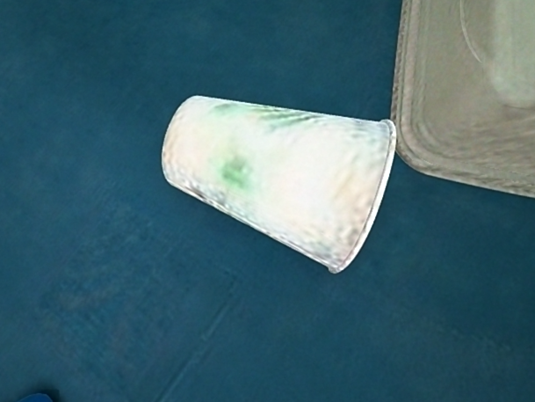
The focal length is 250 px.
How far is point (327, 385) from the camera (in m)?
0.131
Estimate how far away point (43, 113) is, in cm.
18.1
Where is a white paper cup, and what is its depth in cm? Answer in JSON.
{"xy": [319, 216], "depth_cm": 9.2}
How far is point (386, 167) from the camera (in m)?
0.085
